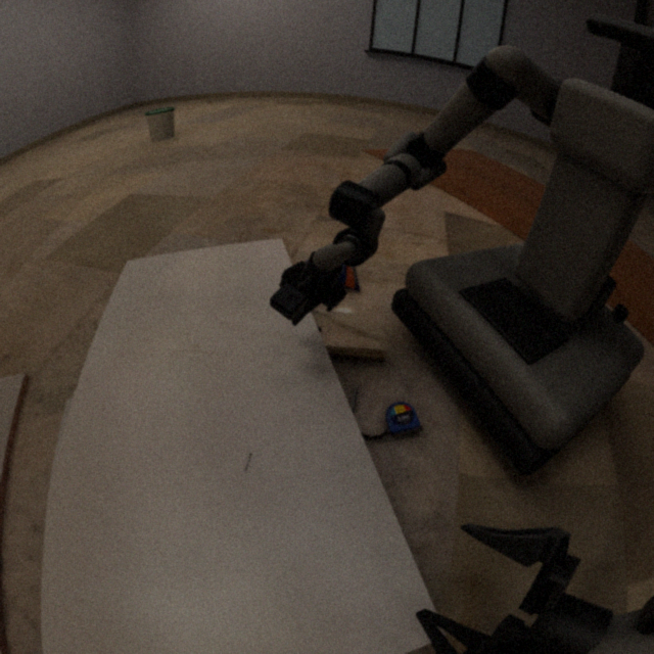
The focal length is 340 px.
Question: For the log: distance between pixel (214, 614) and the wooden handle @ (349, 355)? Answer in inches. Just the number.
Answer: 21.7

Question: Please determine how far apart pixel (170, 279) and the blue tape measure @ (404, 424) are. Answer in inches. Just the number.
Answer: 27.2

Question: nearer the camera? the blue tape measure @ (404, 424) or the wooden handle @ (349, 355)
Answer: blue tape measure

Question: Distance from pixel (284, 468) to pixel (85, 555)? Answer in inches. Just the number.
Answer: 12.7

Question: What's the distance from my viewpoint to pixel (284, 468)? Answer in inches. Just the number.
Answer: 17.5

